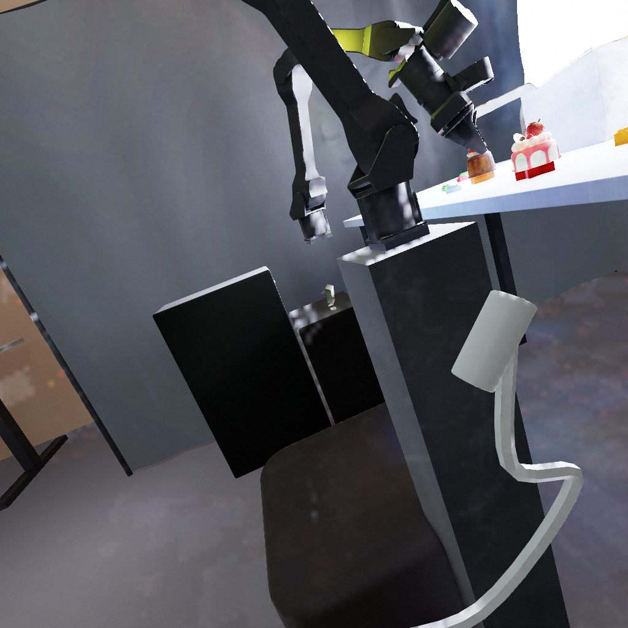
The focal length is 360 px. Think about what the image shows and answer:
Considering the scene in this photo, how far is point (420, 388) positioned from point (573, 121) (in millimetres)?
701

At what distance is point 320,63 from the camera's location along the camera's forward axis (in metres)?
0.392

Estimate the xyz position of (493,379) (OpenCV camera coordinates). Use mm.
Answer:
(54, 20, 108)

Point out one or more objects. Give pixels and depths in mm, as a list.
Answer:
- chocolate cake (480,161): 809 mm
- strawberry cake (538,153): 559 mm

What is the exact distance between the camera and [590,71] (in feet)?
2.199

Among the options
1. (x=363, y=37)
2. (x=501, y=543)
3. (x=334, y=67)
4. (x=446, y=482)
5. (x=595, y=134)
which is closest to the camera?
(x=334, y=67)

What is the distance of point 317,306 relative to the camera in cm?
119.4

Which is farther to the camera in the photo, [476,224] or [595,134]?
[595,134]

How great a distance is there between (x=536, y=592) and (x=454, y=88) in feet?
2.702

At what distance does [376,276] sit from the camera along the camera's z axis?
1.319 feet

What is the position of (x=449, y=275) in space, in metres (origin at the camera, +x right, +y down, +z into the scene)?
(0.160, -0.046, 0.419)

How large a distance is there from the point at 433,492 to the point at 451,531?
0.056 metres

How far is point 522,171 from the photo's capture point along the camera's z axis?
594mm

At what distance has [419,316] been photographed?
1.387 ft

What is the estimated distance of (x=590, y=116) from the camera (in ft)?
2.298

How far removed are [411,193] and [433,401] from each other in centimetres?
26.3

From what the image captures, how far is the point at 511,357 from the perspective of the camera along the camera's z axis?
0.109 m

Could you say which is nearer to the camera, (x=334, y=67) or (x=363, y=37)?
(x=334, y=67)
